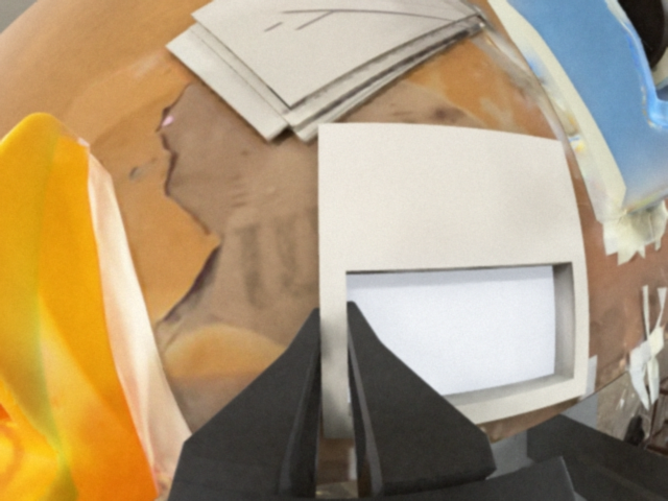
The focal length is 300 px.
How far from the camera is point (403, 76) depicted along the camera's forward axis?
0.142 m

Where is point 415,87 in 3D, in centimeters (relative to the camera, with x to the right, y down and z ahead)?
(4.3, -8.6, 14.0)

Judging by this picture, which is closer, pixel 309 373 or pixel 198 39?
pixel 309 373

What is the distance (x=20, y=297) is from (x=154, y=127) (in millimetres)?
114

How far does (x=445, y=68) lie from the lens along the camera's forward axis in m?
0.143

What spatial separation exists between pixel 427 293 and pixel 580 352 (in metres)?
0.079

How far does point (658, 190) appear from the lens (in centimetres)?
9.4

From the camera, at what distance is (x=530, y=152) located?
0.369 feet

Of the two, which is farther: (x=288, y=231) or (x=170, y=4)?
(x=170, y=4)

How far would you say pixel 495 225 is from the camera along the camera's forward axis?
10.7 cm

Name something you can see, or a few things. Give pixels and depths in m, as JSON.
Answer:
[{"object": "card sheet", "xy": [249, 77], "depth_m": 0.134}]

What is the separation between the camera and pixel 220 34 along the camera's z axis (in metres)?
0.136

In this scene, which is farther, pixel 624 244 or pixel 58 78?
pixel 58 78

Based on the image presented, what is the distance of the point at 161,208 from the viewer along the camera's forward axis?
0.431 ft

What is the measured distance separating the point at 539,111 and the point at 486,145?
0.073 meters

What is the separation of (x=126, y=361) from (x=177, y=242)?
6.3 centimetres

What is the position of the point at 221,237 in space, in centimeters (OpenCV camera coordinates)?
(-5.0, -0.6, 12.8)

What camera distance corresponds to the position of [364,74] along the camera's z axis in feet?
0.435
